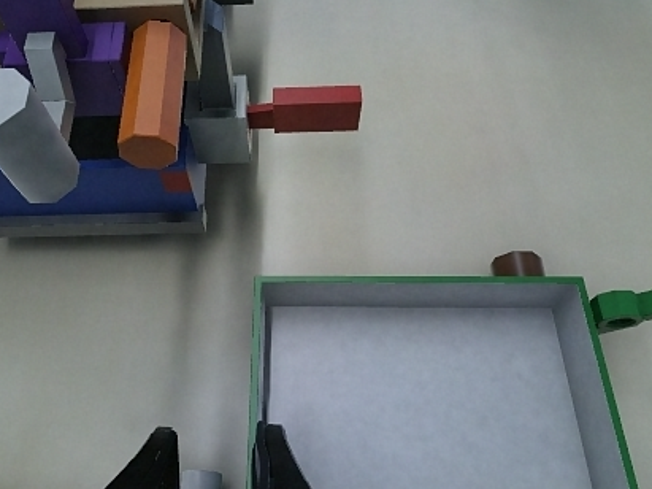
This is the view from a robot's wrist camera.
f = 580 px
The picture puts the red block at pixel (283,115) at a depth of twenty-three centimetres.
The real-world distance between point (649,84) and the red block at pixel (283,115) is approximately twenty-one centimetres.
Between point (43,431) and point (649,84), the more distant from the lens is point (649,84).
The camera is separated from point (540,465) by twenty-three centimetres.
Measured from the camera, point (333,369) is twenty-four centimetres away.
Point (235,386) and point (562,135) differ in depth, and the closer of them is point (235,386).
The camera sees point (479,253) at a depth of twenty-seven centimetres.
